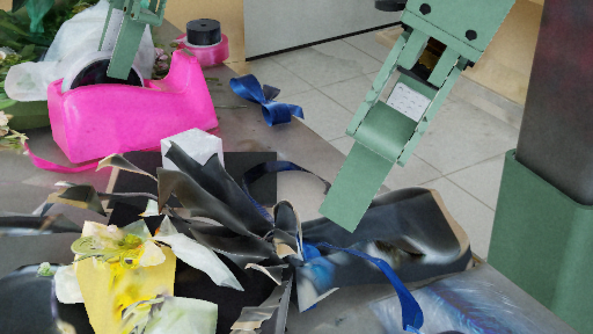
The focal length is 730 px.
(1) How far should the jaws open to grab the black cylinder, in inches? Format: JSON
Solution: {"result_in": 2.0}
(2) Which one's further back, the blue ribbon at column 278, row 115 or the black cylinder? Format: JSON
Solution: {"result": "black cylinder"}
